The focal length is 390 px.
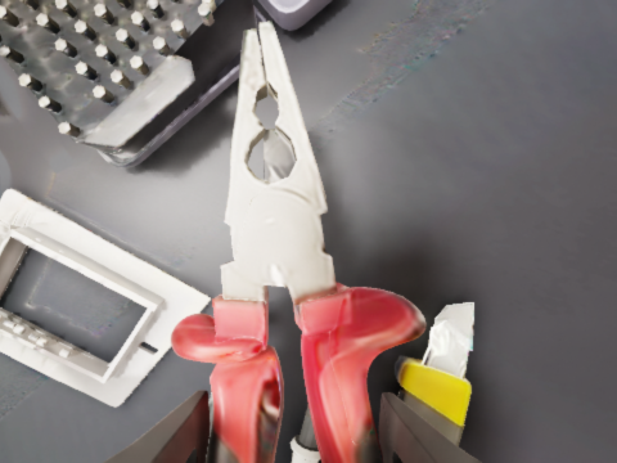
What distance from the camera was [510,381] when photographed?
0.184 meters

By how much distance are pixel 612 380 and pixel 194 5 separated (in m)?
0.238

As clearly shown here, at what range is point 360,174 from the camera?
0.591ft

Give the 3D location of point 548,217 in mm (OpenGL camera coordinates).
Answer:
(110, 6, -184)

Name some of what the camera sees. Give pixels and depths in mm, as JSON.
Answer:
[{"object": "combination pliers", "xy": [356, 335], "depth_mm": 100}, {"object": "screwdriver bit case", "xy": [161, 138], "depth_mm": 165}]

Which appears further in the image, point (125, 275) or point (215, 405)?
point (125, 275)

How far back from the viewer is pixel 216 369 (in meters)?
0.103

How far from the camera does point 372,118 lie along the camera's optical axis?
0.591 feet

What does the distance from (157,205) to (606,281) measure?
21.0 cm

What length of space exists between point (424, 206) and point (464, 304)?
4.7cm

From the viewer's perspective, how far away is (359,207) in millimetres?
180

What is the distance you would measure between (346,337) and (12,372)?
171 mm

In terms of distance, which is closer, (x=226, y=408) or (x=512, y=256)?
(x=226, y=408)

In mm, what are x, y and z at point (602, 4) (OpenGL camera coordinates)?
(133, 103, -184)

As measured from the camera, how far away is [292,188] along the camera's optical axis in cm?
10.0

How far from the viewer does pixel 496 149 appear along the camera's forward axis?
0.599 ft

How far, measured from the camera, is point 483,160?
18.2 centimetres
